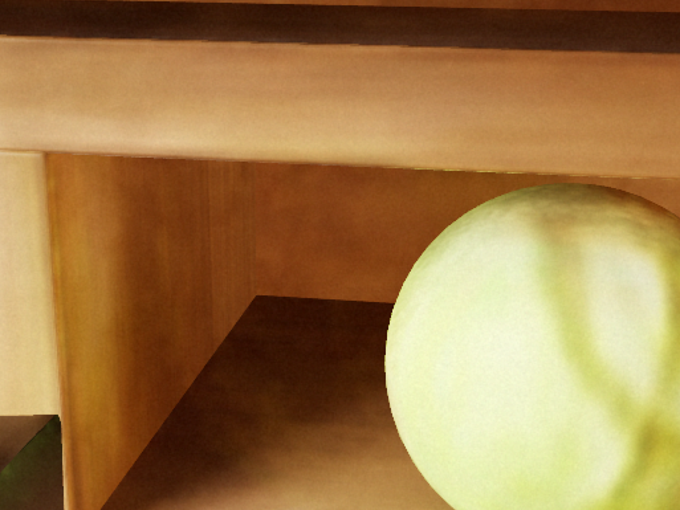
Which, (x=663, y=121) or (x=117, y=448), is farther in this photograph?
(x=117, y=448)

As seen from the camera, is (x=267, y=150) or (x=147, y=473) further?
(x=147, y=473)

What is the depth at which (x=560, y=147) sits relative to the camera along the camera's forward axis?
0.14 metres

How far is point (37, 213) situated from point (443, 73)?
0.07 m

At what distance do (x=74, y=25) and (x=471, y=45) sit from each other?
0.07 meters

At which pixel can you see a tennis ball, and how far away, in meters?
(619, 375), 0.145 meters

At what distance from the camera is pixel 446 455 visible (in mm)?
159

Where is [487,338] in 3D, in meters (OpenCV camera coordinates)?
(0.022, 0.013, 0.151)

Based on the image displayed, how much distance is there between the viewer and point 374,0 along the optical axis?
0.28 m

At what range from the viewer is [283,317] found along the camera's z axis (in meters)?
0.29

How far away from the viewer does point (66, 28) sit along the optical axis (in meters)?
0.17

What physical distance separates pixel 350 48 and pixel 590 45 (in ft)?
0.12

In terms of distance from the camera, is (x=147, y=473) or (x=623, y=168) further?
(x=147, y=473)

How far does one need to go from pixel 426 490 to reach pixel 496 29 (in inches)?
3.53

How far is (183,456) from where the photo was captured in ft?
0.68

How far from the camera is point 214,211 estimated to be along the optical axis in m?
0.25

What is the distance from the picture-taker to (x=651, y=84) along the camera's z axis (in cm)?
14.0

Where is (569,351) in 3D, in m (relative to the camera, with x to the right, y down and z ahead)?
(0.034, 0.014, 0.146)
